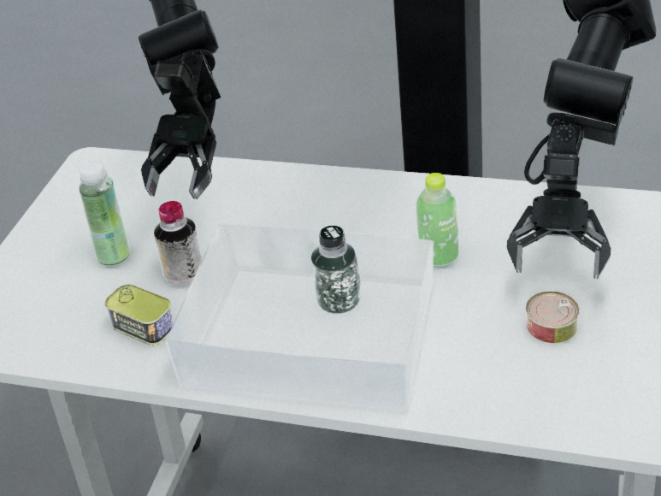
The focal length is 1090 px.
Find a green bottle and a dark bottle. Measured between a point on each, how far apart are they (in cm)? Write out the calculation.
Green bottle: pixel (432, 218), depth ≈ 164.9 cm
Dark bottle: pixel (343, 288), depth ≈ 159.9 cm
Offset in the image plane ≈ 16.8 cm
Depth offset = 164.9 - 159.9 = 5.0 cm
Straight-line distance = sqrt(offset in the image plane^2 + depth offset^2) = sqrt(16.8^2 + 5.0^2) = 17.5 cm
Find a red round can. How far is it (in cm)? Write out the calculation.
Position in the image: (547, 322)
Edges: (526, 316), (578, 316)
Size in the image = 578 - 526 = 52 px
Physical size ≈ 7.4 cm
Distance = focal length * physical size / size in the image = 1090 * 7.4 / 52 = 155.1 cm
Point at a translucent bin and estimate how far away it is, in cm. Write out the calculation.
Position in the image: (281, 346)
Edges: (183, 301), (424, 327)
Size in the image = sqrt((424 - 183)^2 + (327 - 301)^2) = 242 px
Physical size ≈ 35.1 cm
Distance = focal length * physical size / size in the image = 1090 * 35.1 / 242 = 158.1 cm
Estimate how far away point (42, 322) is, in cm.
167.6
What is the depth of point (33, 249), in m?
1.832
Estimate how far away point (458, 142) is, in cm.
237.8
